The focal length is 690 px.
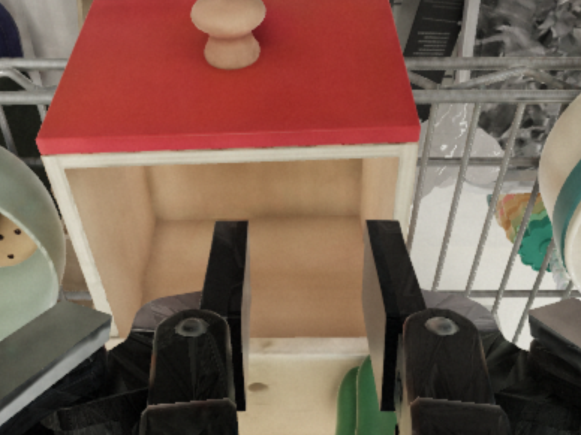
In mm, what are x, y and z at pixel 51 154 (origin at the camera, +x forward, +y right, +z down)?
(205, -71, -19)

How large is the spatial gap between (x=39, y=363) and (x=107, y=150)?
0.118 metres

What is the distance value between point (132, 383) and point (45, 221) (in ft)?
0.708

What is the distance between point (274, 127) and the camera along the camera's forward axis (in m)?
0.201

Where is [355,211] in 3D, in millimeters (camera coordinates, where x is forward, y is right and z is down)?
(341, 32, -3)

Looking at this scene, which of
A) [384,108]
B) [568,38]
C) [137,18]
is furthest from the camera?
[568,38]

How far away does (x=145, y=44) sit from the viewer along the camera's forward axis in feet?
0.780

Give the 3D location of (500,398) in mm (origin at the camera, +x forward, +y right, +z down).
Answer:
(104, 31, 27)

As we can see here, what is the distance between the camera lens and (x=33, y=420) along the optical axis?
95 mm

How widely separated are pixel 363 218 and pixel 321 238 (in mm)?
22

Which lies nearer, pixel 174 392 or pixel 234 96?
pixel 174 392

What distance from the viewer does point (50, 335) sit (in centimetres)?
10.0

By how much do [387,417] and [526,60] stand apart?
0.614 ft

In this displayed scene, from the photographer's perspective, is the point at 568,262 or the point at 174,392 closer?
the point at 174,392

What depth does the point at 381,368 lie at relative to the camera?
12.4 cm

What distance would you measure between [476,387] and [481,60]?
258mm

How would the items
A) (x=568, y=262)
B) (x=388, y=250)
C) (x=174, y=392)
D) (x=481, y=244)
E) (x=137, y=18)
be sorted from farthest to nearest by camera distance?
(x=481, y=244) → (x=568, y=262) → (x=137, y=18) → (x=388, y=250) → (x=174, y=392)

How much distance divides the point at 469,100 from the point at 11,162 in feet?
0.669

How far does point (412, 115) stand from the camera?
204 mm

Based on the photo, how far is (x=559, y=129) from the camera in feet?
1.006

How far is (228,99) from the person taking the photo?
8.36 inches

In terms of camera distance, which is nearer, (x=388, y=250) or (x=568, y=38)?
(x=388, y=250)

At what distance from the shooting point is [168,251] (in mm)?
329
